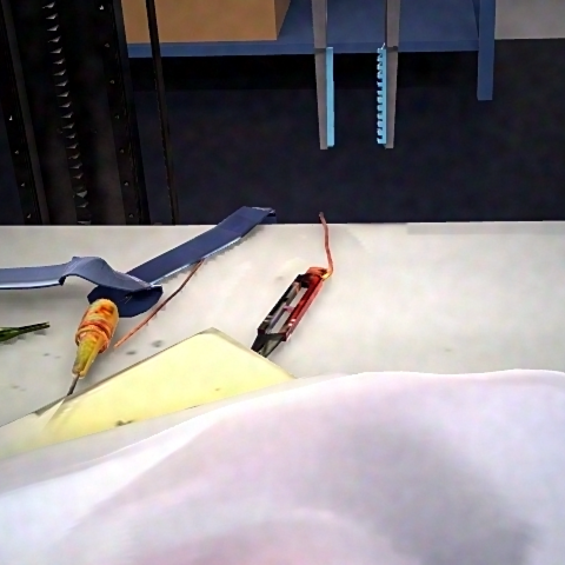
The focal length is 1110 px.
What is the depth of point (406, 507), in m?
0.359
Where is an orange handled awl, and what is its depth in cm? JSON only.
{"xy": [100, 319], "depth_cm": 60.0}
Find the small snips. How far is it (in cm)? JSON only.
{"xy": [261, 344], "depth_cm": 59.8}
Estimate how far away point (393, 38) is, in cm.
53.7
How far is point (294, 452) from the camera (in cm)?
38.7
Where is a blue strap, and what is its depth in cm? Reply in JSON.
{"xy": [178, 259], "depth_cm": 68.5}
